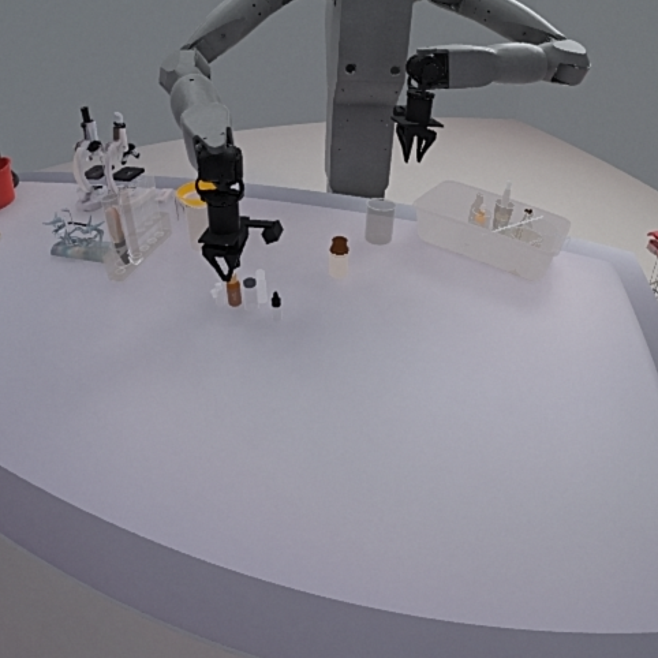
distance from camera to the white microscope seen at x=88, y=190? 123.2 cm
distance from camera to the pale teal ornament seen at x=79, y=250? 103.1 cm
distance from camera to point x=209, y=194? 75.8 cm
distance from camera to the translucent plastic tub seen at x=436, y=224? 105.9 cm
